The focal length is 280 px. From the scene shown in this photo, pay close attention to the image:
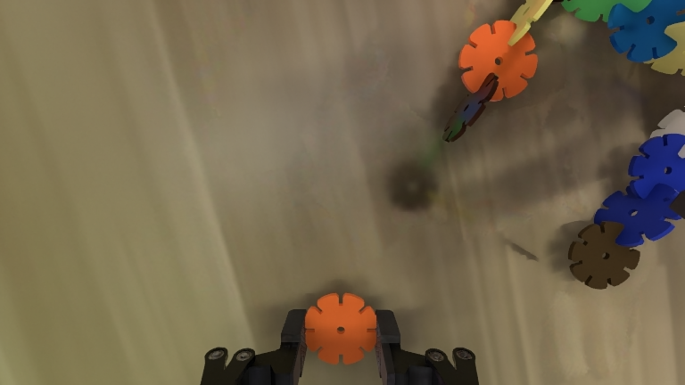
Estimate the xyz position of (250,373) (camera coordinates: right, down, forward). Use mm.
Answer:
(-31, 62, 96)

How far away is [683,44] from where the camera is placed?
11.9cm

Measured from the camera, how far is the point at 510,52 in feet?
0.39

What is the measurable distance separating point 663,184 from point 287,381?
175 mm

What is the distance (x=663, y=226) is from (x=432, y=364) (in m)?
0.11

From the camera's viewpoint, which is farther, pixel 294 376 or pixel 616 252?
pixel 616 252

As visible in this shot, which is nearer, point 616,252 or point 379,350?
point 379,350

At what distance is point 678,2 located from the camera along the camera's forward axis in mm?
117

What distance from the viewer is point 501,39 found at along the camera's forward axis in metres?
0.12

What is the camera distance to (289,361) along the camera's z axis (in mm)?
98

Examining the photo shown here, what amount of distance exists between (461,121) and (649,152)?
0.09 meters

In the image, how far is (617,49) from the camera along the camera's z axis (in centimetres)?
12.0

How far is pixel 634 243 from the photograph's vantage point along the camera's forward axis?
12.1 centimetres

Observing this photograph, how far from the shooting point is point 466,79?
0.12m

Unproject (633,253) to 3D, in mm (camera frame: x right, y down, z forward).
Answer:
(135, 28, 130)

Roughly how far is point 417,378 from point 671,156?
0.482 ft

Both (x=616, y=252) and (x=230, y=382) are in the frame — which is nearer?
(x=230, y=382)
